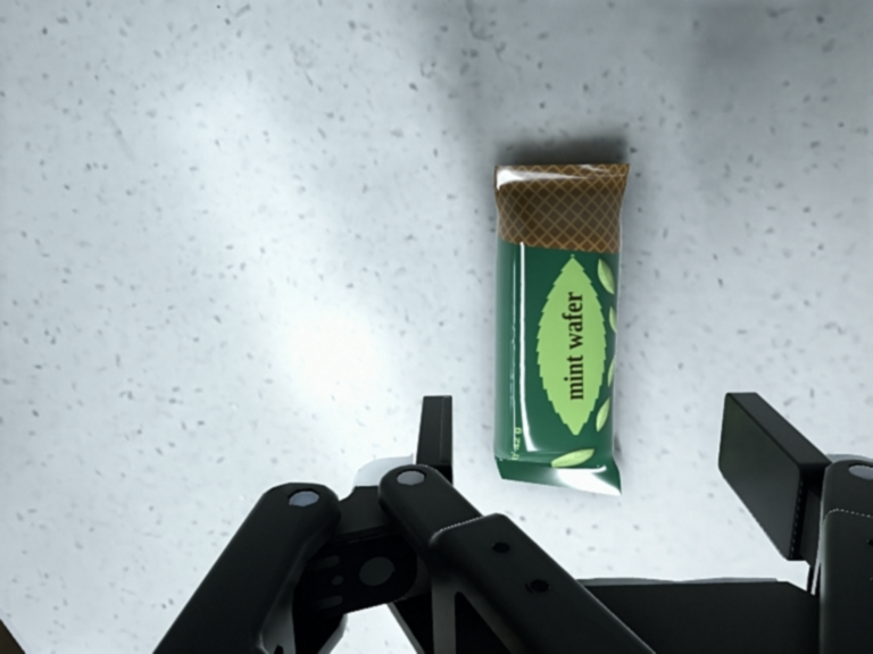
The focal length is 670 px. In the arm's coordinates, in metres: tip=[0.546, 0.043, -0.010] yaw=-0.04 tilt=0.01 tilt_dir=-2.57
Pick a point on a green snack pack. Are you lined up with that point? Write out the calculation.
Green snack pack: pixel (555, 425)
Spot straight below the gripper: (548, 337)
Offset right in the picture ~ 0.003 m
Offset up in the picture ~ -0.034 m
Picture right, in the arm's axes = (cos(yaw), sin(yaw)) = (cos(-0.04), sin(-0.04)) = (0.999, -0.040)
Picture up, in the arm's axes = (-sin(yaw), cos(yaw)) = (0.040, 0.999)
Move = offset right * picture right + offset up * picture up = 0.003 * (0.999, -0.040) + (-0.034) * (0.040, 0.999) = (0.002, -0.034) m
New position = tip + move = (0.546, 0.043) + (0.002, -0.034) = (0.548, 0.009) m
Distance to move = sqrt(0.002**2 + (-0.034)**2) = 0.034 m
Lined up (within 0.02 m)? 0.034 >= 0.02, so no
